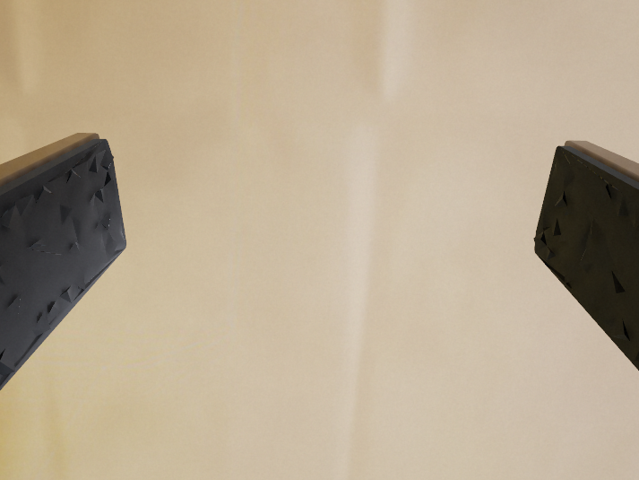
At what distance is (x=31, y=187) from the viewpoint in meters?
0.07

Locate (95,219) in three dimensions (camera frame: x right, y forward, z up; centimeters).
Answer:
(-3.9, 8.5, 0.4)

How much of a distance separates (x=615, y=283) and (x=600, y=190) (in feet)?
0.05

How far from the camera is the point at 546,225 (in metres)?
0.09

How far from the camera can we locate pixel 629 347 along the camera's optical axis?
0.07 meters

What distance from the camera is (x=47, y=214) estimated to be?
70 mm

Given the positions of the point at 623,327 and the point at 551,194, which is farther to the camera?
the point at 551,194

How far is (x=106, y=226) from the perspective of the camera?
87mm

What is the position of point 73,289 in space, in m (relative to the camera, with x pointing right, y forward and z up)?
(-0.039, 0.077, -0.008)

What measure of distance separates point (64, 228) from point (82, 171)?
0.01 m

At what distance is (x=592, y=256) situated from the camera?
7.5cm

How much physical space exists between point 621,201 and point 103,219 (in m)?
0.09

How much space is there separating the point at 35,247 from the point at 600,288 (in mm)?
83

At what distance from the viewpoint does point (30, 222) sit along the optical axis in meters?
0.07

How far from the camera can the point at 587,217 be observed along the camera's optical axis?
0.251 ft

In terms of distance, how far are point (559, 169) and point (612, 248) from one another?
0.02 metres

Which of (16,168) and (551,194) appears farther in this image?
(551,194)

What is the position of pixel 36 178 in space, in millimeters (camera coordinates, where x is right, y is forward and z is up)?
(-39, 68, 9)

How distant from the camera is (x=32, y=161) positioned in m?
0.07
